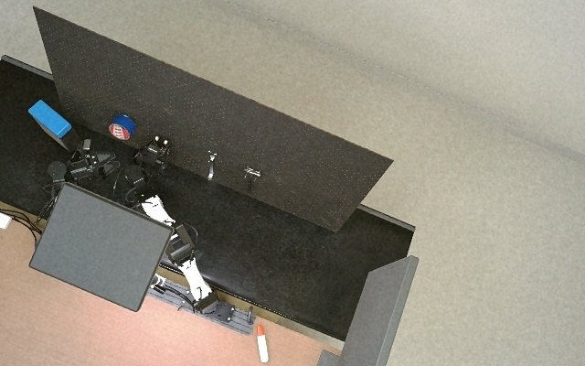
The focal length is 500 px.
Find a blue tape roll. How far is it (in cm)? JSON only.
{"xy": [123, 135], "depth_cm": 193.5}
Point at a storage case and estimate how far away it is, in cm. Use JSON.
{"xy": [49, 116], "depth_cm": 186.8}
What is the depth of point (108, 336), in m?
1.886
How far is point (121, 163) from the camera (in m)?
2.060
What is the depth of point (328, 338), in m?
2.722
